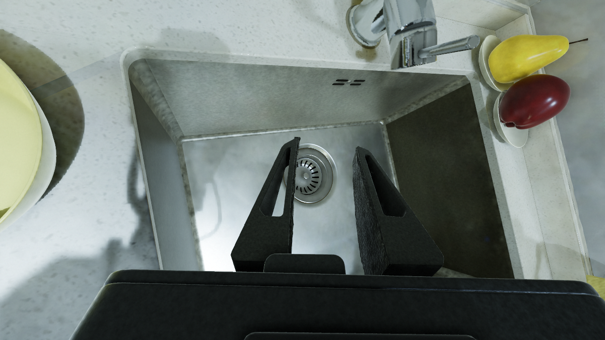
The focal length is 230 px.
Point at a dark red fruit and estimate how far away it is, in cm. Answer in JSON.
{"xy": [520, 112], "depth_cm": 35.8}
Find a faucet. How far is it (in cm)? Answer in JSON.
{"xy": [410, 41], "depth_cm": 21.2}
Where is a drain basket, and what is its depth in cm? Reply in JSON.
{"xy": [303, 182], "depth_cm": 49.3}
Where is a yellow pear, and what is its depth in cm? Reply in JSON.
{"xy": [527, 57], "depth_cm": 35.4}
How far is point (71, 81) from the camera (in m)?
0.150
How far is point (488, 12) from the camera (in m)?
0.372
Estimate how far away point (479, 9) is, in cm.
35.8
